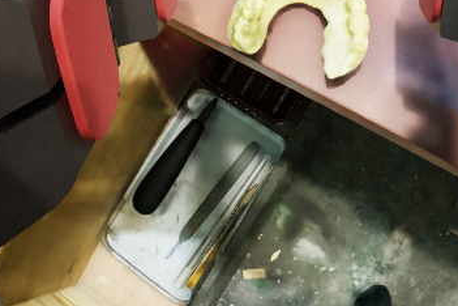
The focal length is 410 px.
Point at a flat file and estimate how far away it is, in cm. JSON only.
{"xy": [222, 191], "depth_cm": 36.6}
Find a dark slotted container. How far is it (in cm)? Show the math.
Position in the image: (210, 75)
Opposite edges: (201, 63), (293, 111)
Span in pixels = sqrt((293 - 201)**2 + (111 - 63)**2) = 104 px
True span ~ 9.8 cm
Depth = focal length * true span / span in pixels = 410 * 9.8 / 104 = 38.6 cm
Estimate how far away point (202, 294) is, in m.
0.329
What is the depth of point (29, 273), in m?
0.262
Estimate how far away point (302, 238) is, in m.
0.351
